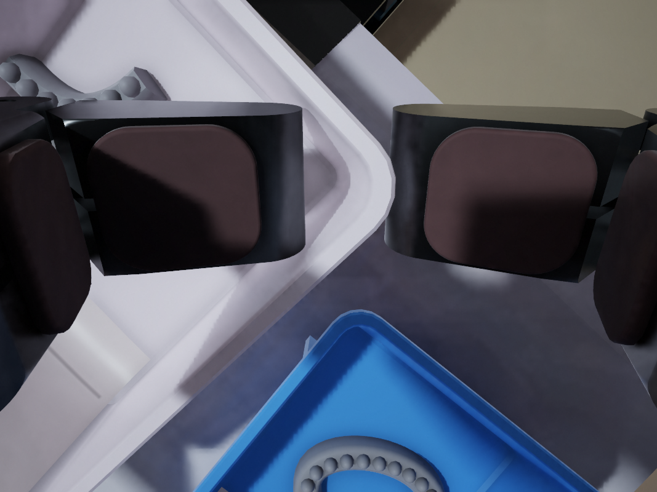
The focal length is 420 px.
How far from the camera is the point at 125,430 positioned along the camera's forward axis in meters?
0.119

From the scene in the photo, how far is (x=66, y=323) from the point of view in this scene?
7.1 centimetres

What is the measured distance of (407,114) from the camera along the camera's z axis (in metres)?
0.088

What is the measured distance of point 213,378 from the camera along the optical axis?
0.104 m

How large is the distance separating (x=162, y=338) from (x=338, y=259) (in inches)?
4.83

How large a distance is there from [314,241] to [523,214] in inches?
1.91

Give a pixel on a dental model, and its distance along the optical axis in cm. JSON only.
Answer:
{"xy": [339, 459], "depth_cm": 21.8}

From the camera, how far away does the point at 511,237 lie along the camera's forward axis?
0.285 feet

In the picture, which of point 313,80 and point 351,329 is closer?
point 313,80

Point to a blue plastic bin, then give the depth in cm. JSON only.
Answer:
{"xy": [356, 396], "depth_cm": 22.6}

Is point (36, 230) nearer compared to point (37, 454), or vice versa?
point (36, 230)

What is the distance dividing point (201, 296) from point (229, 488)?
0.125 meters

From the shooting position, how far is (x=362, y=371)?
0.739 ft

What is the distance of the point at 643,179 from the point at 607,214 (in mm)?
24

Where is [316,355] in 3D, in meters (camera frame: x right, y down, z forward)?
(-0.004, 0.040, 0.155)

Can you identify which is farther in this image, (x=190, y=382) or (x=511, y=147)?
(x=190, y=382)

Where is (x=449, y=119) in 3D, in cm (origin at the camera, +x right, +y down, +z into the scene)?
(2.5, -2.6, 8.4)

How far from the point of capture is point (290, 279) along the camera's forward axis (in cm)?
9.5

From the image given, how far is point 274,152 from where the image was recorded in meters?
0.088
